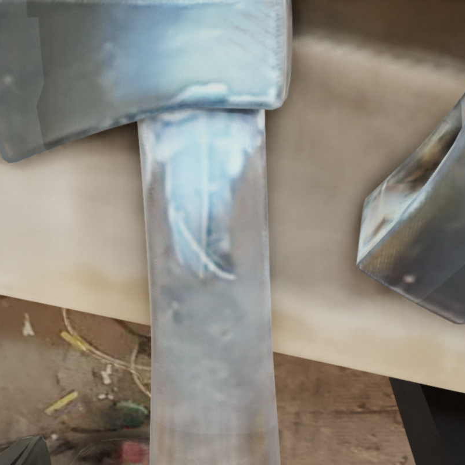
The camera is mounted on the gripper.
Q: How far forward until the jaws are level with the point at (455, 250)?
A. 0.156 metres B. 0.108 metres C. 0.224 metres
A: B. 0.108 metres
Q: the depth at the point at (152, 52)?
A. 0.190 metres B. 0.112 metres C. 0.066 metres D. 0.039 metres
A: A. 0.190 metres
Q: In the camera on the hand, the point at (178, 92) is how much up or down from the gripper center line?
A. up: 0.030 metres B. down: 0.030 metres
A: A. up: 0.030 metres
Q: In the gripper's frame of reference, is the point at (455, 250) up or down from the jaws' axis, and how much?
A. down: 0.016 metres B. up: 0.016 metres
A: A. down: 0.016 metres
